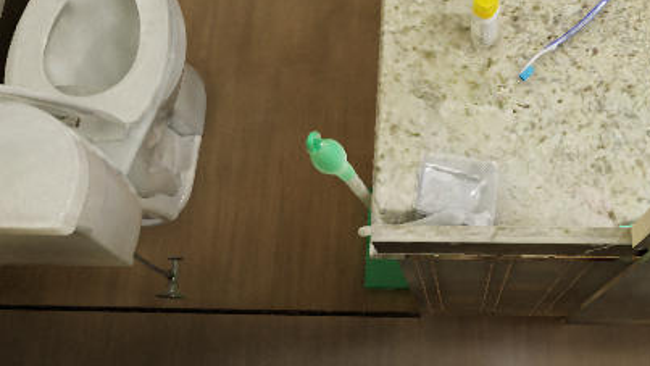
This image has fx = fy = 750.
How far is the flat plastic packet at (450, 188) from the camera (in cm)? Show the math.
Real span ~ 10.8 cm
Edge pixels: (416, 183), (496, 196)
Apparent span = sqrt((496 - 416)**2 + (196 - 183)**2) = 81 px
Distance from the camera = focal length * real span / apparent span = 750 * 10.8 / 81 = 100.0 cm
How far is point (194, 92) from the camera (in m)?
1.922
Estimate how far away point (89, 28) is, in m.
1.763
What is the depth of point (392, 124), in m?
1.045
